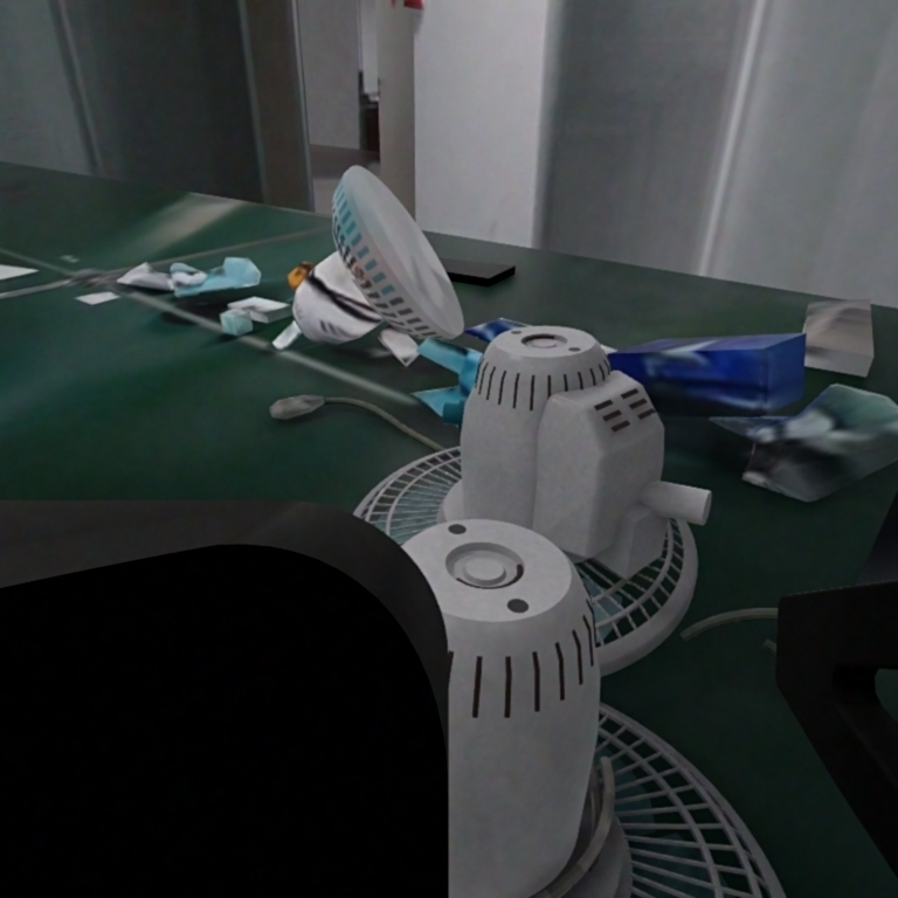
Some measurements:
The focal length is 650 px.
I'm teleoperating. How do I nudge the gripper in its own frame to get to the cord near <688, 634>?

It's 125 mm right, 88 mm down and 235 mm forward.

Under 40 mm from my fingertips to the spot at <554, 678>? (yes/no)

No.

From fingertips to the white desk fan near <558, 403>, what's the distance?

It measures 228 mm.

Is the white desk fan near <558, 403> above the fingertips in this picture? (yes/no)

Yes.

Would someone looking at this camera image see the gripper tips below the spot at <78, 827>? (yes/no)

No.

